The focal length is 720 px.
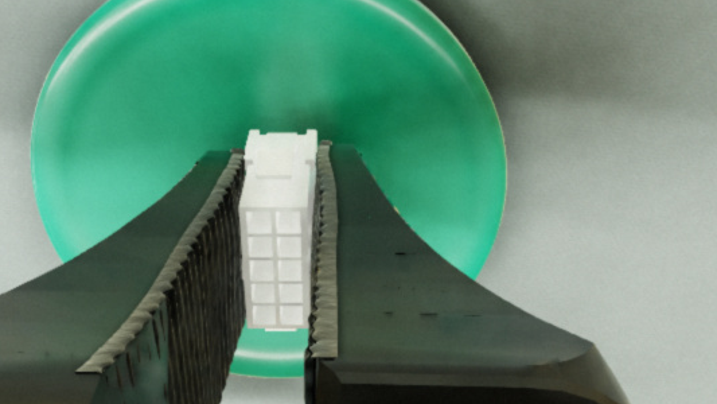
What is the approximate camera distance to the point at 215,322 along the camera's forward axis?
0.095 meters

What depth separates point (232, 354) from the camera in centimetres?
10.8

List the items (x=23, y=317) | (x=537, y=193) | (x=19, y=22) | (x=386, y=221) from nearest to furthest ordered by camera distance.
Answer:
1. (x=23, y=317)
2. (x=386, y=221)
3. (x=19, y=22)
4. (x=537, y=193)

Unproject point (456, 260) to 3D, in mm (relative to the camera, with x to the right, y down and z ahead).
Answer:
(19, 11, 141)

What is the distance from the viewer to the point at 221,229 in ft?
0.304

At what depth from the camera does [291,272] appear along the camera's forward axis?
0.110 m

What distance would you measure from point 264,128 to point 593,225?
0.070 meters

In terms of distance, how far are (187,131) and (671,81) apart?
0.290 ft

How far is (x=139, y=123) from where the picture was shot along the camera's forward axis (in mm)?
126

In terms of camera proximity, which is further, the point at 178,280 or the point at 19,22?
the point at 19,22

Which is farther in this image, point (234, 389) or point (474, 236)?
point (234, 389)

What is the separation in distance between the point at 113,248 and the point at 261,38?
0.052m

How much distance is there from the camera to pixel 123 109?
0.408ft

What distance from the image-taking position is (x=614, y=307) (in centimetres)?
15.9

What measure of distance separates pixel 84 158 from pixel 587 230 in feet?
0.325

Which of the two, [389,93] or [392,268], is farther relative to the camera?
[389,93]

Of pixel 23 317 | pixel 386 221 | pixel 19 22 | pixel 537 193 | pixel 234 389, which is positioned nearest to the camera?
pixel 23 317

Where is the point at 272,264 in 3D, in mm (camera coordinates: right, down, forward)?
(-13, 10, 112)

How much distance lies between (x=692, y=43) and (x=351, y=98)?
61 millimetres

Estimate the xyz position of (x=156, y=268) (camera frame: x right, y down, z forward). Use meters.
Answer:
(-0.021, 0.007, 0.074)

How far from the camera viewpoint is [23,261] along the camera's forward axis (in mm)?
148

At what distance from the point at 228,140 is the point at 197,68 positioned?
0.049 ft

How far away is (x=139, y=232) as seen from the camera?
3.30 inches
